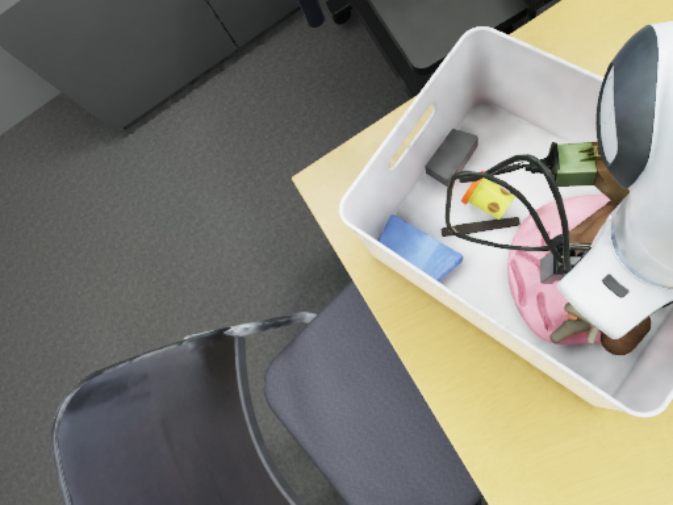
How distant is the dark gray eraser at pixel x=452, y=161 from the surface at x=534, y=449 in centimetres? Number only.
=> 37.9
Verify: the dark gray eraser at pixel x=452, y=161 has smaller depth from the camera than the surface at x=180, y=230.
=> Yep
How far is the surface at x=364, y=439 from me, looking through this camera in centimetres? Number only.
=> 93.0
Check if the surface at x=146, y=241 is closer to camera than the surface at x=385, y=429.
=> Nope
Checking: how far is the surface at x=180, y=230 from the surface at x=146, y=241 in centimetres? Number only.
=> 14.6
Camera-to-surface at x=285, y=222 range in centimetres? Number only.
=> 192.0
